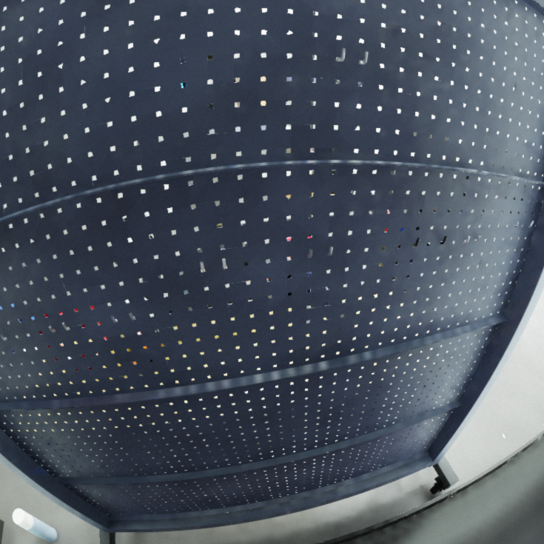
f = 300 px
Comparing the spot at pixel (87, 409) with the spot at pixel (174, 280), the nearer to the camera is the spot at pixel (174, 280).
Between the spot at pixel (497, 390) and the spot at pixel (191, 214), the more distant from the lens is the spot at pixel (497, 390).
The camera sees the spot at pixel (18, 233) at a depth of 10.0 inches.
